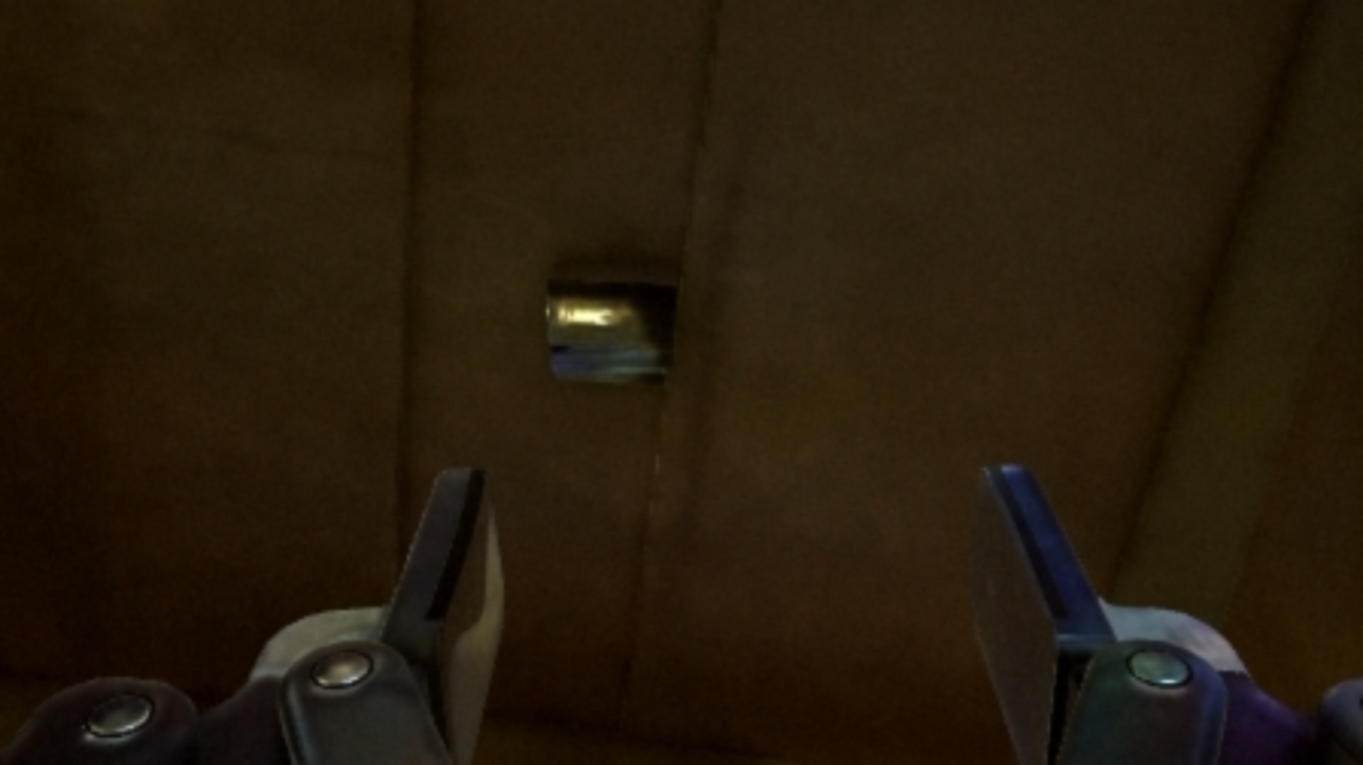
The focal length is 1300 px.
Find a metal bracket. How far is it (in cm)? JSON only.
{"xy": [593, 311], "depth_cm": 43.4}
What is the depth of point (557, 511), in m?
0.49
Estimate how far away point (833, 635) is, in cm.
50.8
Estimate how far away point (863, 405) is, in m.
0.47
